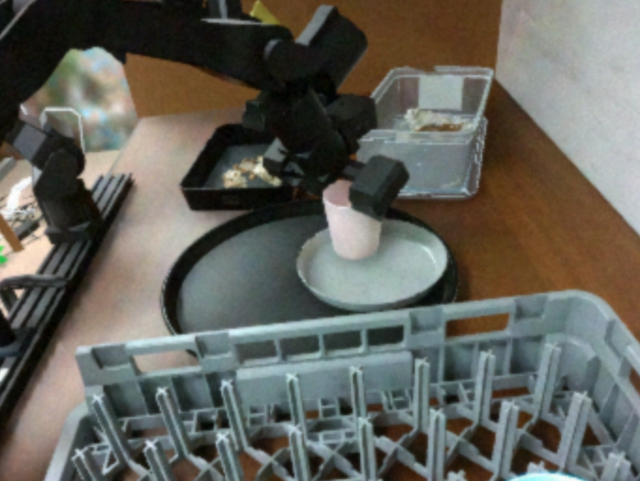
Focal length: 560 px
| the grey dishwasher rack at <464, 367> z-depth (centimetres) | 53.5 |
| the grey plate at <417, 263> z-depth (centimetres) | 70.9 |
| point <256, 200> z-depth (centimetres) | 86.6 |
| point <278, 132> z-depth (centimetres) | 57.5 |
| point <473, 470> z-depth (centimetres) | 46.5 |
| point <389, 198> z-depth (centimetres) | 59.6 |
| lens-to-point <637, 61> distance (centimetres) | 71.7 |
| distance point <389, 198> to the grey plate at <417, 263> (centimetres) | 14.4 |
